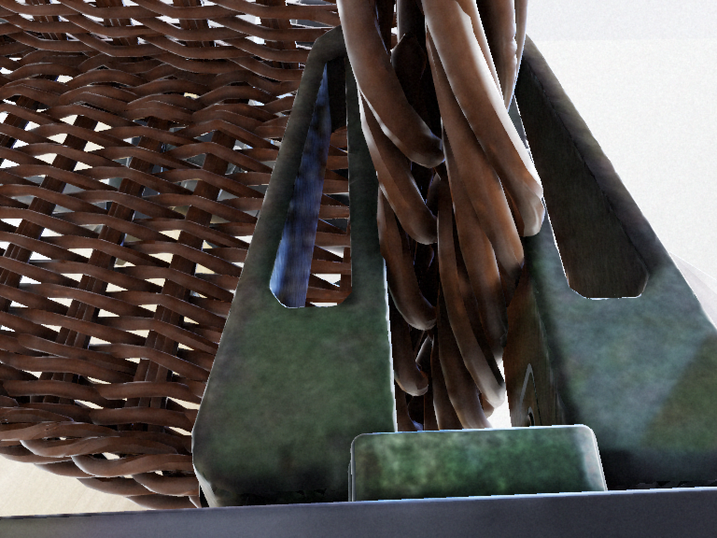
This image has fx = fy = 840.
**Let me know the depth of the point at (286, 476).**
about 6.7 centimetres

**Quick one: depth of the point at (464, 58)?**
about 6.3 centimetres

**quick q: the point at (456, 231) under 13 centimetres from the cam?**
yes

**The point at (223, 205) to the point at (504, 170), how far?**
about 11.6 centimetres

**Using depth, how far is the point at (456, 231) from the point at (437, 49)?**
about 2.1 centimetres

